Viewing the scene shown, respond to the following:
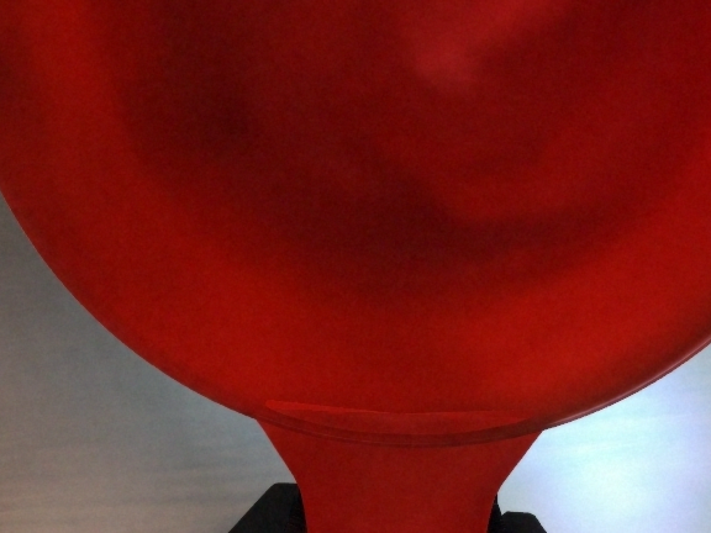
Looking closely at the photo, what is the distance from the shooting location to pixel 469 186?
8.8 centimetres

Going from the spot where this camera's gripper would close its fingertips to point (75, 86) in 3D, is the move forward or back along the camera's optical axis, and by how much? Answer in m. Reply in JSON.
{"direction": "back", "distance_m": 0.024}

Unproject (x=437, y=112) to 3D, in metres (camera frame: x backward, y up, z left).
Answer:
(-0.084, 0.017, -0.009)

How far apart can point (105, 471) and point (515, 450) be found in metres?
0.254

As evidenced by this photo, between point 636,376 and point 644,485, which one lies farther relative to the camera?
point 644,485

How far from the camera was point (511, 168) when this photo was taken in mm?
86

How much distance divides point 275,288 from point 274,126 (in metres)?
0.018

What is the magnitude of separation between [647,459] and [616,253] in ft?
0.771

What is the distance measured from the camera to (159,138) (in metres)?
0.082

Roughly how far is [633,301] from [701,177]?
13 mm

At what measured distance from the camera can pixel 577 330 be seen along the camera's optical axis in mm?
74

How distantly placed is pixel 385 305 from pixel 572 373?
0.078 ft

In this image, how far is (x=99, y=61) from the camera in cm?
7.5

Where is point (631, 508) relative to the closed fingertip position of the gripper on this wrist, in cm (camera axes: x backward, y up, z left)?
(-20.2, -6.0, -10.1)

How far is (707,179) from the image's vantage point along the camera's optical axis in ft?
0.232

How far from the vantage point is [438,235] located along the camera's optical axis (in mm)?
90

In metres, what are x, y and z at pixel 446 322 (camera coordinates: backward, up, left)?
(-0.084, -0.006, -0.010)

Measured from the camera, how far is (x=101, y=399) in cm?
27.8

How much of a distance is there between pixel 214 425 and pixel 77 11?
228mm

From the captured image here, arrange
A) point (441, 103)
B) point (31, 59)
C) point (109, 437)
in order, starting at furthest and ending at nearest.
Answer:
point (109, 437), point (441, 103), point (31, 59)

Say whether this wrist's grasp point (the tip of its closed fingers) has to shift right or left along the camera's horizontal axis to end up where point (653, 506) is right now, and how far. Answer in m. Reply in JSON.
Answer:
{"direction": "right", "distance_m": 0.110}

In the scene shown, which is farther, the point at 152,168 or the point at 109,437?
the point at 109,437

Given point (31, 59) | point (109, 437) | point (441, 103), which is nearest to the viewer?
point (31, 59)

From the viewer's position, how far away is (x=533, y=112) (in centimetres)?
8.3

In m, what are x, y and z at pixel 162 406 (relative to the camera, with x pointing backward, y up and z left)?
(-0.279, -0.050, 0.069)

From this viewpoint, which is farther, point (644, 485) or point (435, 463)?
point (644, 485)

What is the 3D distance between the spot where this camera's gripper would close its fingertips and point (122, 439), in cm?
21.4
